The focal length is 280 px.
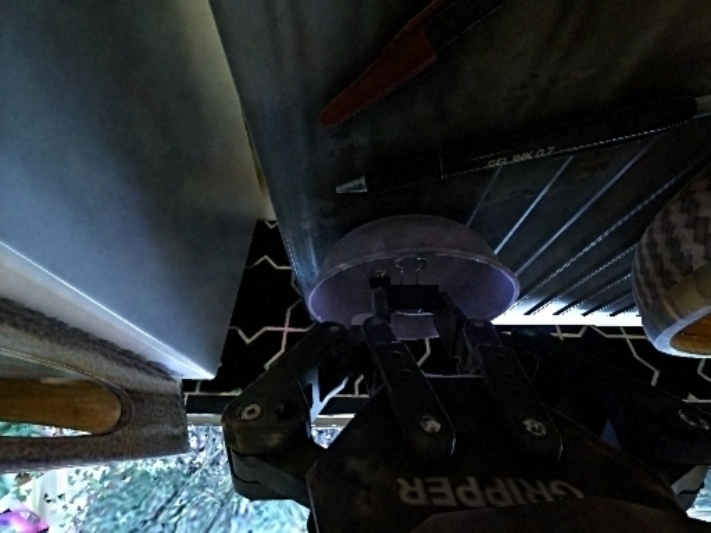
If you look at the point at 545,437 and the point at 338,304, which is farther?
the point at 338,304

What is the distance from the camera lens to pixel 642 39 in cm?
8.7

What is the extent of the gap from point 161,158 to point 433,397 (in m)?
0.221

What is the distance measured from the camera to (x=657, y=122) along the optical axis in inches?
3.91

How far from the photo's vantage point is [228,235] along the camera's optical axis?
1.053 feet

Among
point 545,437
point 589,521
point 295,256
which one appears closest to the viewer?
point 589,521

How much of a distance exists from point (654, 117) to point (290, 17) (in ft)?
0.418

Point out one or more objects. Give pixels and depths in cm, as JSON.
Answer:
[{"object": "black binder clip", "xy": [408, 296], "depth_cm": 16.0}, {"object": "brown tray", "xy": [90, 374], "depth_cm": 17.3}, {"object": "pen", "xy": [549, 139], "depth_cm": 10.7}]

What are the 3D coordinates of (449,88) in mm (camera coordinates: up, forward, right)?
(63, 99, 33)

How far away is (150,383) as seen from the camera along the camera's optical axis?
0.231 m

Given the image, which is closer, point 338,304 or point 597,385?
point 597,385

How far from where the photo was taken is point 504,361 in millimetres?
91

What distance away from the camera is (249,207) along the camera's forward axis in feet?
1.282

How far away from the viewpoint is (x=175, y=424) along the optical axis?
0.255 m

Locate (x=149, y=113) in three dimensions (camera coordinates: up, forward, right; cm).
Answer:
(9.7, 17.6, -13.0)

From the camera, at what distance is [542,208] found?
0.494 feet

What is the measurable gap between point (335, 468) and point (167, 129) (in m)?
0.231

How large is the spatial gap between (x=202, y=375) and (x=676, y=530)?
335 millimetres
